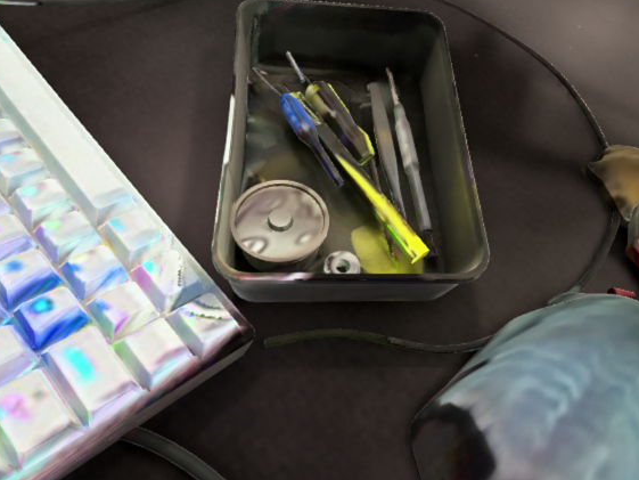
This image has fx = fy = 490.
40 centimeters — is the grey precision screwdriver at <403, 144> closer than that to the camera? Yep.
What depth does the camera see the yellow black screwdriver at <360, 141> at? 24.2 centimeters.
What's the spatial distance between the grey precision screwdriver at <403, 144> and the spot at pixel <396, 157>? 0.9 centimeters.
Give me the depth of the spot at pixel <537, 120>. 28.9 centimeters.
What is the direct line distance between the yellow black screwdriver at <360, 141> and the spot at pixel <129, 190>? 11.0 centimeters.
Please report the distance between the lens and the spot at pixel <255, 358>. 20.9 centimeters.
